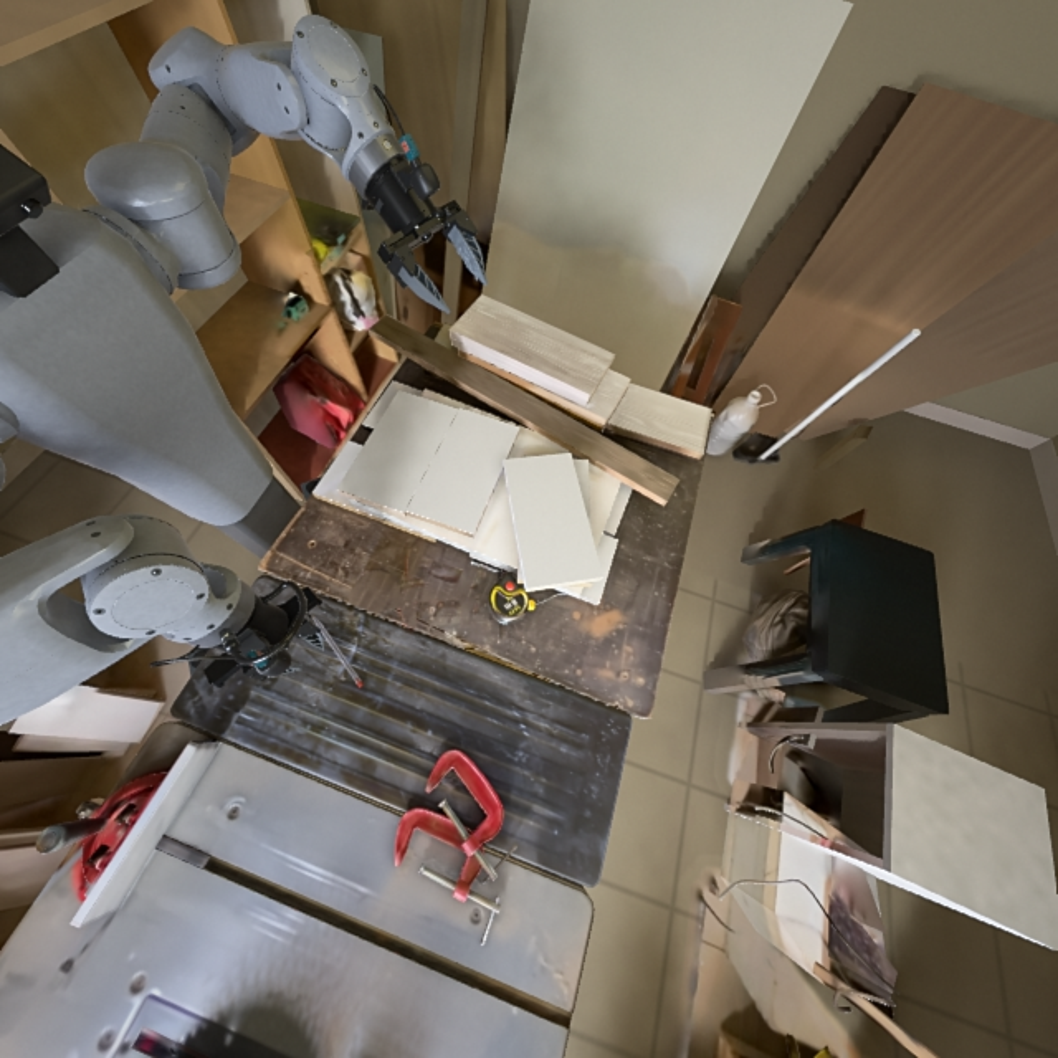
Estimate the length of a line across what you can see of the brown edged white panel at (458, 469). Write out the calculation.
True size ≈ 12.7 cm
Edge pixels: (433, 458), (496, 485)
Size in the image = √((496 − 433)² + (485 − 458)²) = 69 px
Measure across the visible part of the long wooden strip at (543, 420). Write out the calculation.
True size ≈ 70.7 cm
Edge pixels: (373, 324), (672, 493)
Size in the image = √((672 − 373)² + (493 − 324)²) = 343 px
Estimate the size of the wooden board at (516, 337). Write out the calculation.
True size ≈ 30.9 cm
Edge pixels: (464, 313), (602, 378)
Size in the image = √((602 − 464)² + (378 − 313)²) = 153 px
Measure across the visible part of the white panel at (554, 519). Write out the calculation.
True size ≈ 12.7 cm
Edge pixels: (514, 527), (586, 514)
Size in the image = √((586 − 514)² + (527 − 514)²) = 73 px
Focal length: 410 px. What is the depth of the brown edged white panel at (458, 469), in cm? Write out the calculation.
Depth = focal length × true size ÷ size in the image = 410 × 12.7 ÷ 69 = 75.5 cm
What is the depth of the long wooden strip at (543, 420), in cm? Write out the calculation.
Depth = focal length × true size ÷ size in the image = 410 × 70.7 ÷ 343 = 84.5 cm
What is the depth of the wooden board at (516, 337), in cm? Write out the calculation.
Depth = focal length × true size ÷ size in the image = 410 × 30.9 ÷ 153 = 82.8 cm
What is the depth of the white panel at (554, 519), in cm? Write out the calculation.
Depth = focal length × true size ÷ size in the image = 410 × 12.7 ÷ 73 = 71.3 cm
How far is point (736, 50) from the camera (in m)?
0.97
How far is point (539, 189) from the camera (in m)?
1.34
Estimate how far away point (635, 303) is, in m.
1.47
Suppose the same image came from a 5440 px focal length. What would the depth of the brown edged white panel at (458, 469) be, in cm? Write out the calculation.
Depth = focal length × true size ÷ size in the image = 5440 × 12.7 ÷ 69 = 1001.3 cm
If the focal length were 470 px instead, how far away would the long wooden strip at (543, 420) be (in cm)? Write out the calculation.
Depth = focal length × true size ÷ size in the image = 470 × 70.7 ÷ 343 = 96.9 cm
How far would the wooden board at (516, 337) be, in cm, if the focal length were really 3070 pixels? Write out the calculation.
Depth = focal length × true size ÷ size in the image = 3070 × 30.9 ÷ 153 = 620.0 cm
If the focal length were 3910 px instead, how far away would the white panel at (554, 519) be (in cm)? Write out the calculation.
Depth = focal length × true size ÷ size in the image = 3910 × 12.7 ÷ 73 = 680.2 cm
